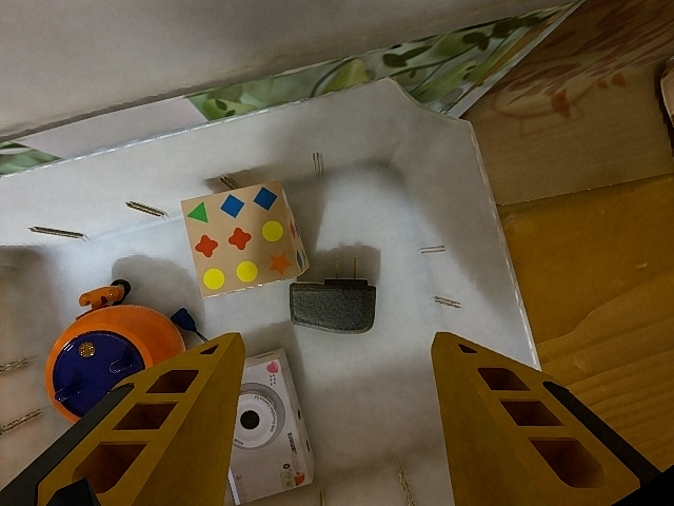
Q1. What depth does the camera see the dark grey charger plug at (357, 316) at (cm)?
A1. Roughly 17.7 centimeters.

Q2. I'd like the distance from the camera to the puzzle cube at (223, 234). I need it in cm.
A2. Roughly 14.7 centimeters.

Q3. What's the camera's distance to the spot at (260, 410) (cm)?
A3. Roughly 17.7 centimeters.

